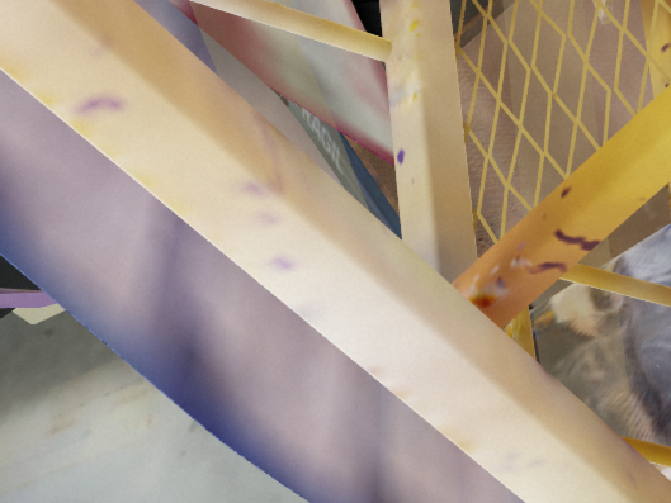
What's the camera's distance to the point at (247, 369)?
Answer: 774 millimetres
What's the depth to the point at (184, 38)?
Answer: 781 millimetres
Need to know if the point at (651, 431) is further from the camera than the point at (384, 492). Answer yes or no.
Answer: yes
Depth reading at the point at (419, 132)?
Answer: 691 millimetres
